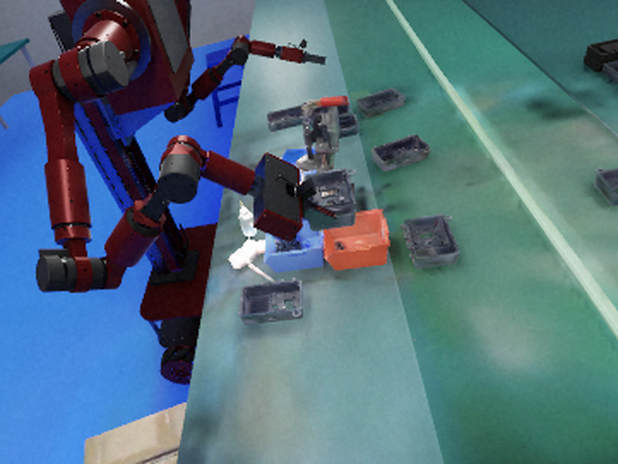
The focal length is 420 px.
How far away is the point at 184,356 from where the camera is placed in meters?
1.580

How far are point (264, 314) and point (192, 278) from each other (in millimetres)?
833

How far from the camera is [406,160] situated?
4.172ft

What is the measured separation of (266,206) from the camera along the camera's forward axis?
2.298ft

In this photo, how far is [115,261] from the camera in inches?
29.22

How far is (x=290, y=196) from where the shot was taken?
759 millimetres

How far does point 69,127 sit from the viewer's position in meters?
0.823

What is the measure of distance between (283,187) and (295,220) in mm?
74

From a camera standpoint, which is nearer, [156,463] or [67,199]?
[67,199]

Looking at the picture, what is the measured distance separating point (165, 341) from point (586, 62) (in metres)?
1.719

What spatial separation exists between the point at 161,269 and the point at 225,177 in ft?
3.489

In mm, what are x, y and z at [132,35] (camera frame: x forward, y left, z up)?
(982, 410, 434)

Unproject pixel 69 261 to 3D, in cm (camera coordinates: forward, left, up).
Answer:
(73.4, 45.1, -5.5)

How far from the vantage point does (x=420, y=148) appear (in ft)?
4.347

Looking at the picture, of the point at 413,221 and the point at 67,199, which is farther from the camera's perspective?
the point at 413,221

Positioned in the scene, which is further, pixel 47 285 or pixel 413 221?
pixel 413 221

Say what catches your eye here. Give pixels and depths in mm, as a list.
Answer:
- red bin [368,250]: 944 mm
- dark grey housing [394,149]: 1343 mm

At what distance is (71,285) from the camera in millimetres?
727
